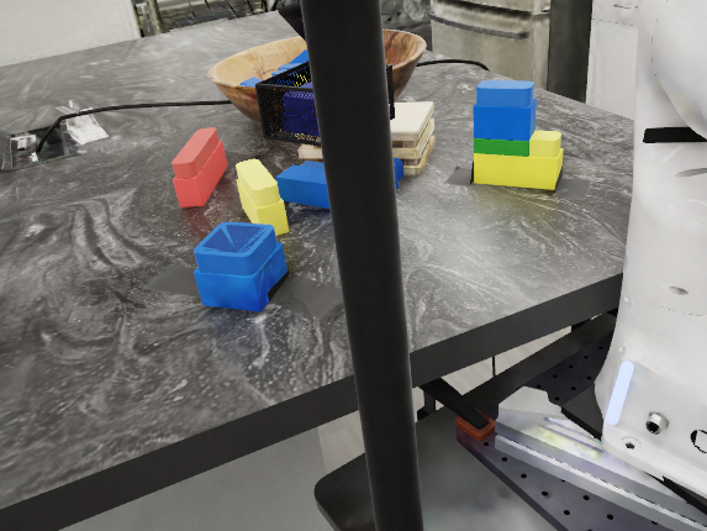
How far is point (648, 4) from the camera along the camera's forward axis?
1.541 feet

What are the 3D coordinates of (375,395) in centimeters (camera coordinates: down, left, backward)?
(7.5, -1.3, -36.8)

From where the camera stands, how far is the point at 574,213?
67.8cm

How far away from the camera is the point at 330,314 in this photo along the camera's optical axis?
0.569 meters

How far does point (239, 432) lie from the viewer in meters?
0.478

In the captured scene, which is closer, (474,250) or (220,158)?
(474,250)

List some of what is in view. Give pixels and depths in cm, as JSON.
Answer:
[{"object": "yellow building block", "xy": [257, 192], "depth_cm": 68.0}, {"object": "black mesh tray", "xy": [264, 85], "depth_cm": 65.6}, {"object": "square blue brick", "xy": [252, 250], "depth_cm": 56.6}, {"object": "red building block", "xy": [205, 166], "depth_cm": 81.3}, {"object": "green brick", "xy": [504, 145], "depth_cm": 72.4}, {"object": "yellow brick", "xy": [491, 166], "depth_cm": 74.4}]

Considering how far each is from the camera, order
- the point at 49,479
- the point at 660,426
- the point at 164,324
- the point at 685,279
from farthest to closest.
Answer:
the point at 164,324, the point at 660,426, the point at 685,279, the point at 49,479

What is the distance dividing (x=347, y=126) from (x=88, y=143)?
0.911 meters

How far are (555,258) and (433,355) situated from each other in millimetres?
170

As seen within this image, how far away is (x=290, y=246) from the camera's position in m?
0.686

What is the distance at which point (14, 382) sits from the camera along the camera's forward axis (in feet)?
1.766

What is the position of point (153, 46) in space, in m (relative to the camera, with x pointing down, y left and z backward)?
(-0.594, 0.543, -1.717)

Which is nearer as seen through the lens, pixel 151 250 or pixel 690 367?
pixel 690 367

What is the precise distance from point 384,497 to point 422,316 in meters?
0.178

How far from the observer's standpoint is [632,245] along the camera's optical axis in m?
0.512

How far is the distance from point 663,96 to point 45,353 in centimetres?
55.4

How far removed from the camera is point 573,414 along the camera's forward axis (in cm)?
59.4
